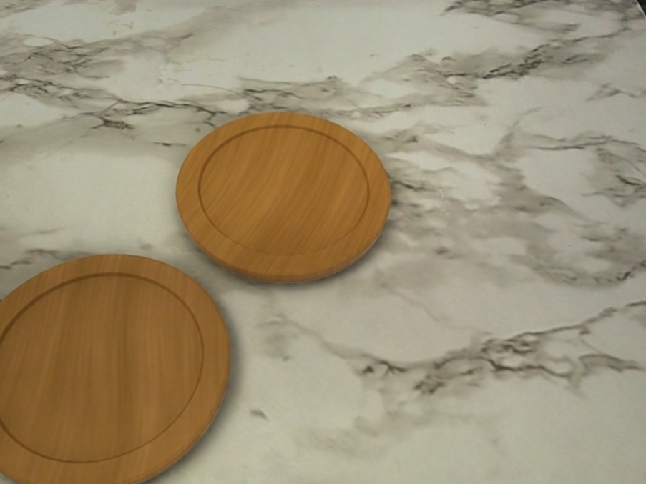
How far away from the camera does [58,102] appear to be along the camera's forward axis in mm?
305

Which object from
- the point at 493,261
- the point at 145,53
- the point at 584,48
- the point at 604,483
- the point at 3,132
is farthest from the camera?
the point at 584,48

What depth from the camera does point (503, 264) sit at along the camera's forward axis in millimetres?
269

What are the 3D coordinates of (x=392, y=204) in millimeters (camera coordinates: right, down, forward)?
(29, -16, 283)

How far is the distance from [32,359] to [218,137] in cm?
11.8

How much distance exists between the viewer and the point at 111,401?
0.711 feet

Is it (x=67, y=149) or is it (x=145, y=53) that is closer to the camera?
(x=67, y=149)

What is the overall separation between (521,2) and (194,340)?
0.269 meters

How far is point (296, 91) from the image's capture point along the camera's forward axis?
320 millimetres

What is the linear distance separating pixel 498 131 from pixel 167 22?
174mm

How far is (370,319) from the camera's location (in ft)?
0.819

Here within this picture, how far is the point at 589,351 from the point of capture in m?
0.248

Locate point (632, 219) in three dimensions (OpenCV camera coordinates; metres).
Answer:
(0.132, -0.010, 0.288)

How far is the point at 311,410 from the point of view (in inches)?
8.93

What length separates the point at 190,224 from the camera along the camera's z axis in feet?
0.851

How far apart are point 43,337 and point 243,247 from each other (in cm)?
7.7

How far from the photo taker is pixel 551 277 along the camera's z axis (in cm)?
26.6

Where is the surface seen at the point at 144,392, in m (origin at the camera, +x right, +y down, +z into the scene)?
(-0.058, 0.049, 0.219)

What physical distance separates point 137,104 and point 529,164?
17.9 centimetres

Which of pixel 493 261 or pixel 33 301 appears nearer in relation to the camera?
pixel 33 301

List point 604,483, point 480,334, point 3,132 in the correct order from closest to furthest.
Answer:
point 604,483 → point 480,334 → point 3,132

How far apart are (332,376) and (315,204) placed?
0.237 ft

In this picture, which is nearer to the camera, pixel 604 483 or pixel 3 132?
pixel 604 483
